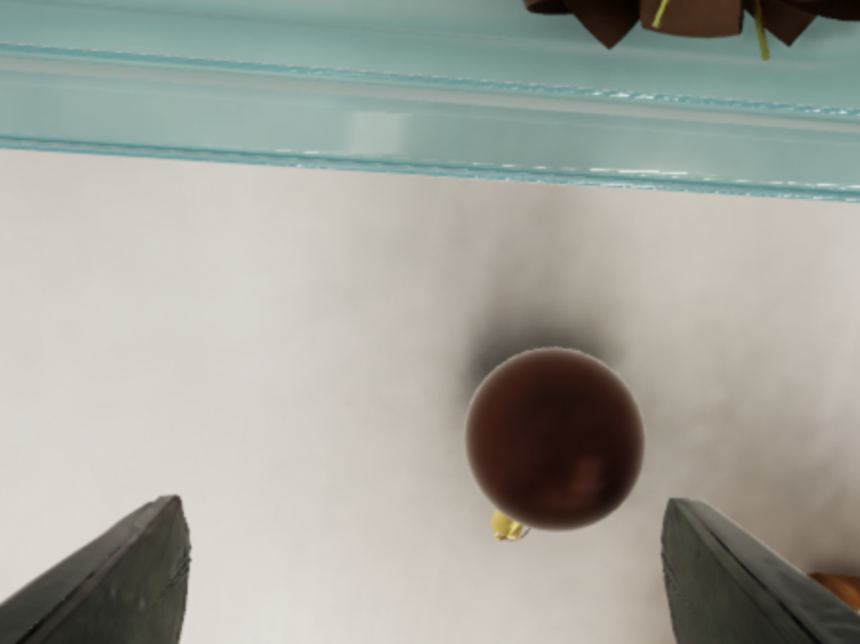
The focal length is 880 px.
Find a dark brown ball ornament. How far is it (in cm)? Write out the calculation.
Position in the image: (546, 434)
Endpoints: (526, 352), (584, 528)
Span in pixels = √((584 - 526)² + (528 - 352)²) = 185 px
Real span ≈ 4.7 cm
Depth = focal length × real span / span in pixels = 880 × 4.7 / 185 = 22.4 cm
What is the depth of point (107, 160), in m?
0.23
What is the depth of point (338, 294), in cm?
24.5
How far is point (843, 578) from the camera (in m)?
0.28
